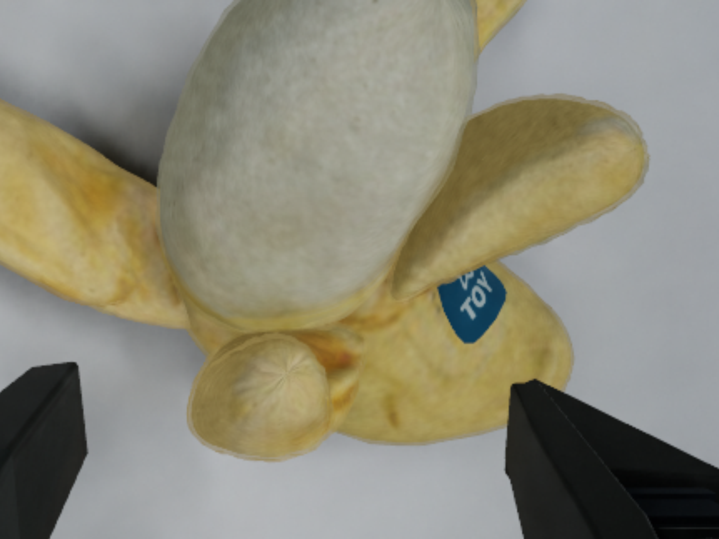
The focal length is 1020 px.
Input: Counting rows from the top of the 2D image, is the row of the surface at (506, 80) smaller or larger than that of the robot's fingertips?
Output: Smaller
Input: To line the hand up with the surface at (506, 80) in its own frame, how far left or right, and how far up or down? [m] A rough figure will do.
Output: Right by 0.05 m, up by 0.03 m
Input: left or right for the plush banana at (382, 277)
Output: Right
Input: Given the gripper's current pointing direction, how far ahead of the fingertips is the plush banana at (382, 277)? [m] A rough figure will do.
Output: ~0.03 m
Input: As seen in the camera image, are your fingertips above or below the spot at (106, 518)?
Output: Above
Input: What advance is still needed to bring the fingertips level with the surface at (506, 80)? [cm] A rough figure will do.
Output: ~10 cm
